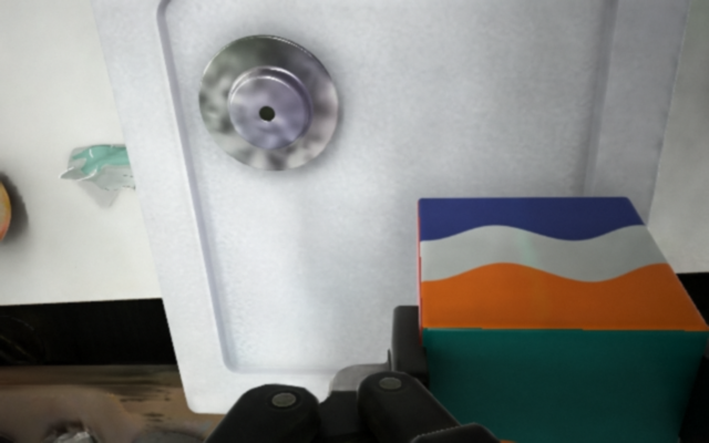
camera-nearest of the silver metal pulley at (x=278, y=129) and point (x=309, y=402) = Point (x=309, y=402).
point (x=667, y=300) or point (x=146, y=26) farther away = Point (x=146, y=26).
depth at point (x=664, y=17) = 19 cm.
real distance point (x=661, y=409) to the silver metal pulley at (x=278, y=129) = 13 cm.
